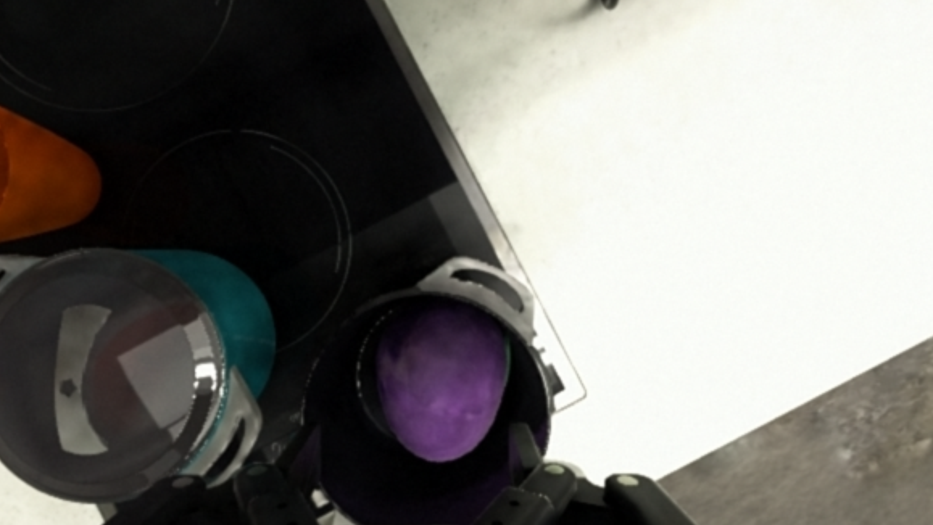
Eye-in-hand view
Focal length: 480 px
### Measure how far the purple plush toy sits above or below the gripper's centerline in the wrist view. Answer in a sentence.
You need 0.8 inches up.

### To center the gripper's aim on the lid, which vertical direction in the camera picture? Answer in a sentence.
Go up to aim at the lid.

### How far ahead of the fingertips is the purple plush toy, measured along the gripper's pointing direction? Tell me briefly.
1.9 inches forward.

### nearest to the jaws — the point at (700, 24) or the point at (609, 137)? Answer in a sentence.
Closer one's the point at (609, 137).

### What lateral offset separates the lid from the gripper's fingertips? Tell me briefly.
Just about 5.7 inches left.

